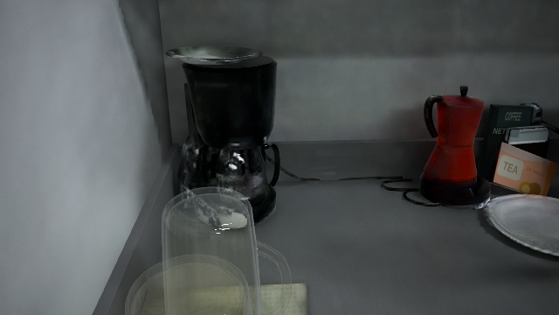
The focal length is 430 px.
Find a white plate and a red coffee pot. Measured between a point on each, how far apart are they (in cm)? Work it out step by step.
White plate: at (521, 227), depth: about 87.3 cm
Red coffee pot: at (452, 150), depth: about 92.9 cm
Gap across the image: about 19.6 cm
Depth gap = 92.9 - 87.3 = 5.6 cm
Straight-line distance = sqrt(gap across the image^2 + depth gap^2) = sqrt(19.6^2 + 5.6^2) = 20.4 cm
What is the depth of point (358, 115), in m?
1.031
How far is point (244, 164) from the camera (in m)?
0.837
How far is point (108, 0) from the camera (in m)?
0.588
